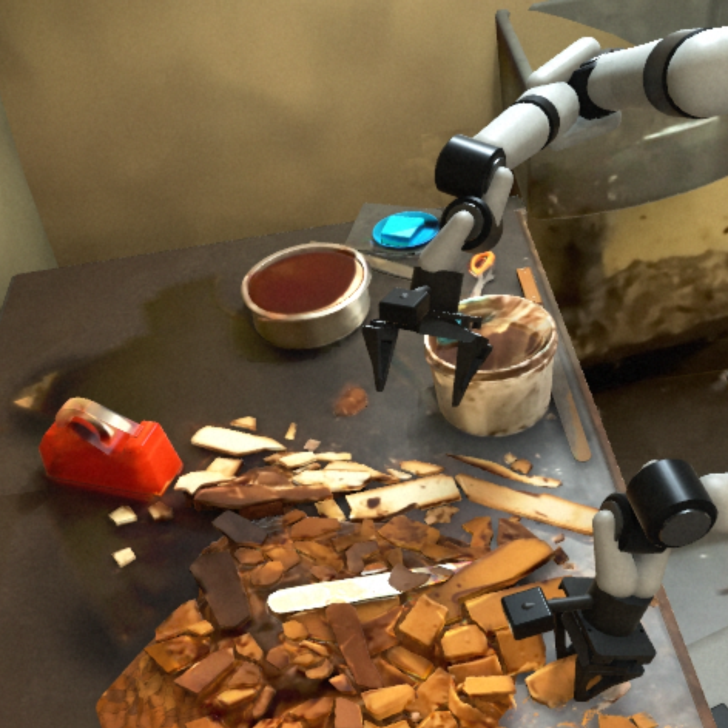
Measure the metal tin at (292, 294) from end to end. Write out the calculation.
Physical size: about 20.1 cm
Endpoints: (240, 294), (368, 294)
Size in pixels = 368 - 240 = 128 px
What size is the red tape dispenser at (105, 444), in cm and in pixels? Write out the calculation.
Physical size: about 18.8 cm
Endpoints: (44, 433), (180, 458)
Size in pixels = sqrt((180 - 44)^2 + (458 - 433)^2) = 138 px
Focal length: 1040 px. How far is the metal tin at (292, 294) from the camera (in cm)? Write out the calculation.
Depth = focal length * physical size / size in pixels = 1040 * 20.1 / 128 = 163.3 cm
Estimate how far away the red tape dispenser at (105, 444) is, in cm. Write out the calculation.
Depth = focal length * physical size / size in pixels = 1040 * 18.8 / 138 = 141.7 cm
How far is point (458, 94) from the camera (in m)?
2.135
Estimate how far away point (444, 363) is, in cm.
133.9
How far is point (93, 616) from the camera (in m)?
1.275
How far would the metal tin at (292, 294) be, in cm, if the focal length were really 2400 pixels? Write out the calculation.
Depth = focal length * physical size / size in pixels = 2400 * 20.1 / 128 = 376.9 cm
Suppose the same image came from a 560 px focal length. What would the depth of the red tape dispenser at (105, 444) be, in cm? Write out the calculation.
Depth = focal length * physical size / size in pixels = 560 * 18.8 / 138 = 76.3 cm
